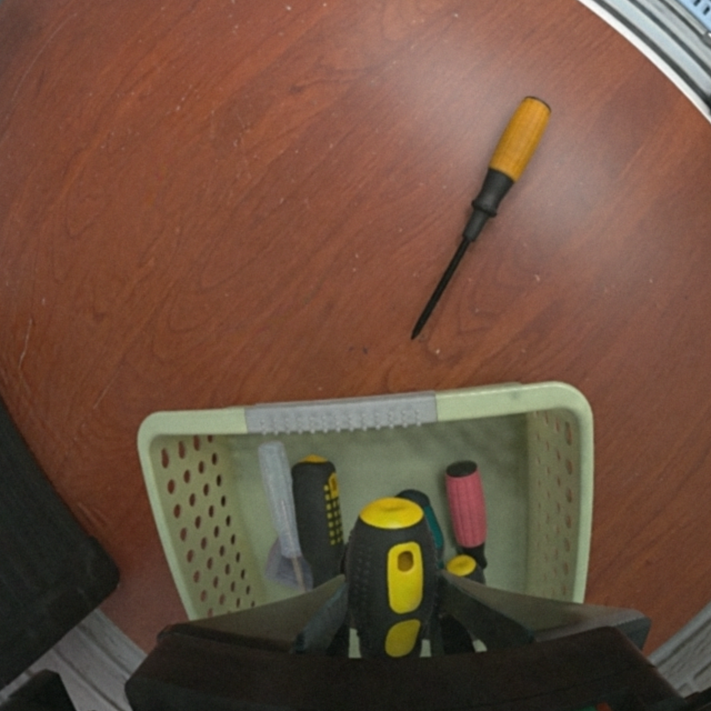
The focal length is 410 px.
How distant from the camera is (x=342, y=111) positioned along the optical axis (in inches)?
9.01

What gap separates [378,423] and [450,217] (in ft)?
0.44

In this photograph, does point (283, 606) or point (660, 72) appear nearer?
point (283, 606)

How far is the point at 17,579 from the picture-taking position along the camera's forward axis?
208 mm

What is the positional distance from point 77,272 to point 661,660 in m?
0.69

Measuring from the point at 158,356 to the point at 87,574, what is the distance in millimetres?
211

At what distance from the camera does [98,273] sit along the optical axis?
0.888ft

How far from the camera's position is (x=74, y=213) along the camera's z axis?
0.27m

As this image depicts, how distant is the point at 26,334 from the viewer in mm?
293

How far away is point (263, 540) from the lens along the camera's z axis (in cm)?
27.2

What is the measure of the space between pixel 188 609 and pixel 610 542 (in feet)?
0.92

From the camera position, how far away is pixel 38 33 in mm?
260

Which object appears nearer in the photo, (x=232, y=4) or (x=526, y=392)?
(x=526, y=392)

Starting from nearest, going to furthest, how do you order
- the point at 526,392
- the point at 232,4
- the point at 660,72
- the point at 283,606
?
1. the point at 283,606
2. the point at 526,392
3. the point at 660,72
4. the point at 232,4

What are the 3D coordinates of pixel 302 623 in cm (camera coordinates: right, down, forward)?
(-0.9, 4.7, 6.1)

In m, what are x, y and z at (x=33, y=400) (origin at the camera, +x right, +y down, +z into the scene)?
(-0.297, 0.052, 0.301)

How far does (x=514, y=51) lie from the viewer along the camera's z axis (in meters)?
0.20
